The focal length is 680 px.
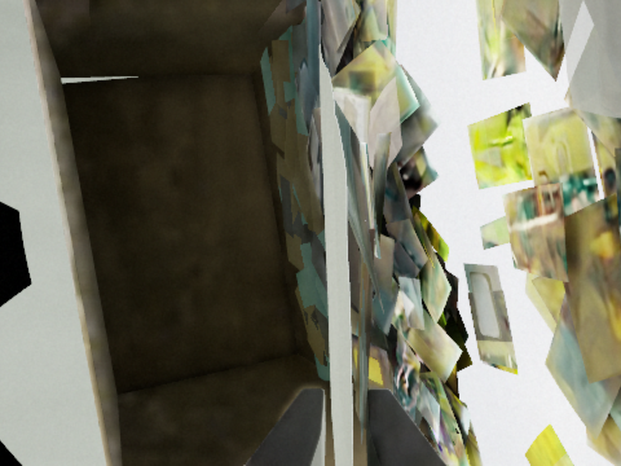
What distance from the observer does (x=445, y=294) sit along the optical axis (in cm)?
26.3

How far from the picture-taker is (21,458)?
0.748m

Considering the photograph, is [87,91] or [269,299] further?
[269,299]

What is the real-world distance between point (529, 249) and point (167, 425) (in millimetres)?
311

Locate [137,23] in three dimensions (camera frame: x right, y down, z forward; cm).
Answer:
(-9.8, -11.9, 39.0)

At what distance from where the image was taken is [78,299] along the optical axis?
0.272 m

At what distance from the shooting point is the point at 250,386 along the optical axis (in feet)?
1.663

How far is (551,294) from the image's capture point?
0.650ft

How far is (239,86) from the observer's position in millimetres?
581

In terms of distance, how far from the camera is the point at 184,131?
1.860 feet

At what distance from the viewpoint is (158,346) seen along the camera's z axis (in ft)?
1.827

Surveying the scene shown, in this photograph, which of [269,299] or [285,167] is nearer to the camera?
[285,167]

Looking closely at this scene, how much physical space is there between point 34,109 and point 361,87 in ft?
1.893

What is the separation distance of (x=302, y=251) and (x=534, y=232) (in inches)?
10.21

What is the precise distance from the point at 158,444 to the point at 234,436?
4.7 cm

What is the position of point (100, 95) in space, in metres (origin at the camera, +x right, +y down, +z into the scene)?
(-0.167, -0.110, 0.549)
